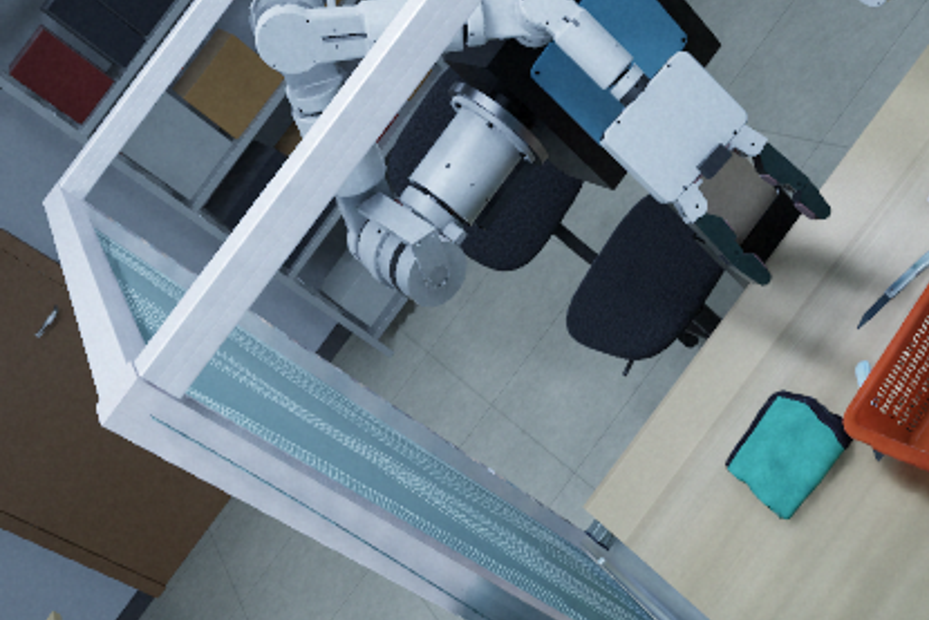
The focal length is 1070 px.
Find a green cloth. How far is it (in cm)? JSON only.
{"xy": [782, 451], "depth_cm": 150.3}
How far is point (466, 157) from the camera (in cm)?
154.7
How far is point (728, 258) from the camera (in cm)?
139.7
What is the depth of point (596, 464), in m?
3.05
